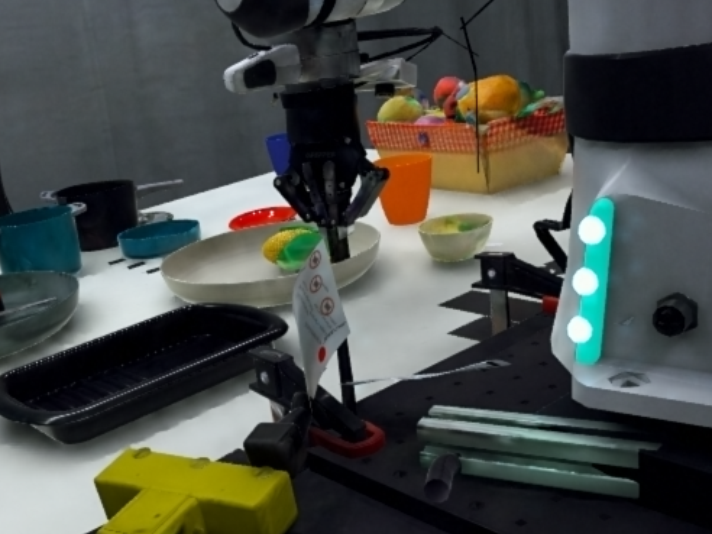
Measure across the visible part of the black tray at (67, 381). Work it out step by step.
Real size ≈ 24.2 cm
Edge pixels: (10, 419), (282, 318)
Size in pixels = √((282 - 10)² + (419 - 318)²) = 290 px
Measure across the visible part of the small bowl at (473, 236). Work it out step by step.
Real size ≈ 7.2 cm
Edge pixels: (421, 241), (490, 233)
Size in pixels = √((490 - 421)² + (241 - 233)²) = 69 px
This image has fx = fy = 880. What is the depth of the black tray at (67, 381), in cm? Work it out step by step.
Distance = focal length · real size / size in pixels = 880 · 24.2 / 290 = 73.4 cm
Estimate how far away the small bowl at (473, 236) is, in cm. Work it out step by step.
Distance = focal length · real size / size in pixels = 880 · 7.2 / 69 = 91.8 cm
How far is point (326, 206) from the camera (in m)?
0.89
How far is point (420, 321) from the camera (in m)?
0.80
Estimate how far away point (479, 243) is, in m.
0.93
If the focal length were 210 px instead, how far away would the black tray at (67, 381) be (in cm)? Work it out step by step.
Distance = focal length · real size / size in pixels = 210 · 24.2 / 290 = 17.5 cm
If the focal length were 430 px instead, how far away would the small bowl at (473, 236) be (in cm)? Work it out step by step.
Distance = focal length · real size / size in pixels = 430 · 7.2 / 69 = 44.9 cm
